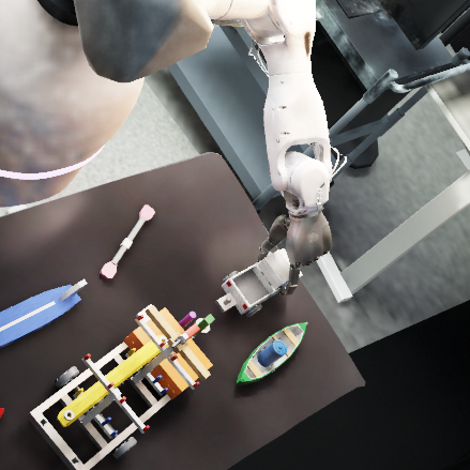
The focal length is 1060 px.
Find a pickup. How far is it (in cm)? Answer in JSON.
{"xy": [258, 283], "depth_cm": 211.3}
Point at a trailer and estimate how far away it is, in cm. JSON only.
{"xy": [172, 381], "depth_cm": 185.4}
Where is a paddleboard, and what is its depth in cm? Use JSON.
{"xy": [13, 319], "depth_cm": 180.4}
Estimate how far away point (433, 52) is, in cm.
307.9
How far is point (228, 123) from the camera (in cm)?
330.6
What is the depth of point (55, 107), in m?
1.542
